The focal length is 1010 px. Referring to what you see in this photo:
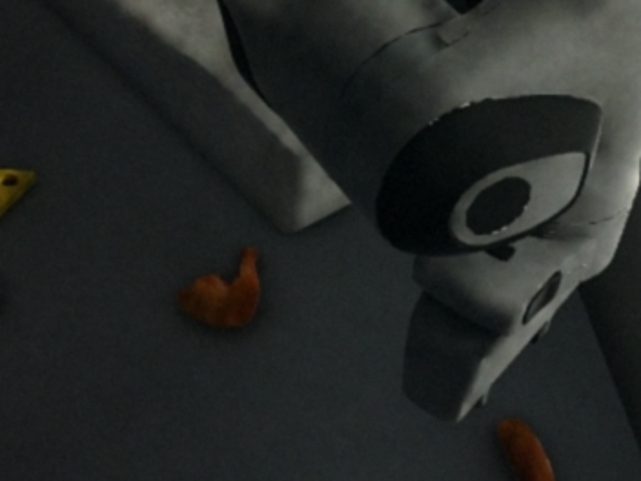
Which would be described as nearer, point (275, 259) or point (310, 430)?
point (310, 430)

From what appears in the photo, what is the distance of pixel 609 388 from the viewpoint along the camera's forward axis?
0.71 metres

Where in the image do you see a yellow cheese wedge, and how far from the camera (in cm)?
[4,186], 74.1 cm

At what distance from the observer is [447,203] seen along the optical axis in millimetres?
418

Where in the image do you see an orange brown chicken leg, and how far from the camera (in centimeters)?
[199, 297], 68.9 centimeters

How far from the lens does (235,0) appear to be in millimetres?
466

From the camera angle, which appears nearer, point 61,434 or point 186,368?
point 61,434

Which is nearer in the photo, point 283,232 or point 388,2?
point 388,2

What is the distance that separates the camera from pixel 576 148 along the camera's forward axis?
1.405 feet

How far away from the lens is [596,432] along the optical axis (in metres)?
0.68

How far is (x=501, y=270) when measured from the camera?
0.50m

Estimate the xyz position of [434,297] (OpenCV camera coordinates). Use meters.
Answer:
(0.060, 0.030, 0.527)

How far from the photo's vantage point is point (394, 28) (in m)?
0.44

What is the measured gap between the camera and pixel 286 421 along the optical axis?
0.66 metres

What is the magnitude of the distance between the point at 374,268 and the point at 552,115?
0.34 metres

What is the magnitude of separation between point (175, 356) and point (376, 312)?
5.70 inches

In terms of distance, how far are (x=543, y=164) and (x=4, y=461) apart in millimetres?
373

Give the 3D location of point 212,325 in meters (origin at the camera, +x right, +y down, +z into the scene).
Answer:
(-0.072, 0.057, 0.693)

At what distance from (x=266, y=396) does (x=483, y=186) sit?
0.30m
